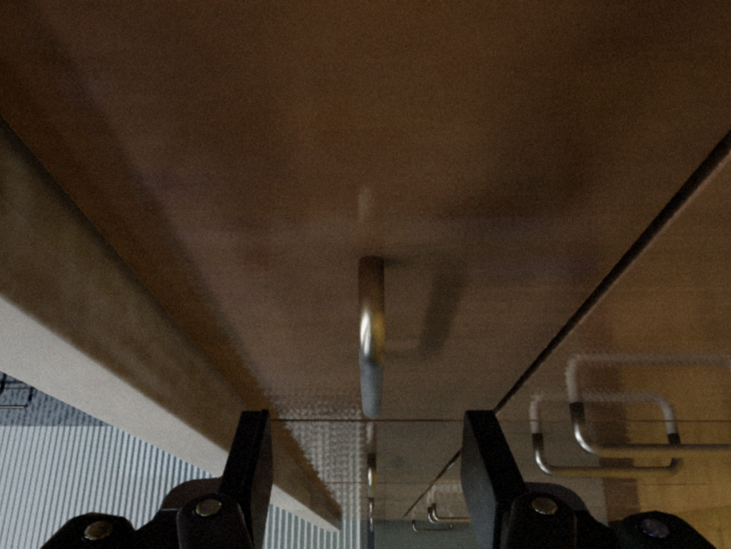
Which is more close to camera, point 114,414 or point 630,256?
Answer:
point 630,256
Depth of point 49,100 from the viewer in centimeters?
Answer:
approx. 13.2 cm
How far is point 641,120 from me, looking through this camera in centimeters?
Answer:
approx. 14.0 cm
Point 344,222 closer than point 352,95?
Answer:
no
For this image, determine the depth of point 164,105. Give it in centimeters.
Answer:
approx. 13.4 cm
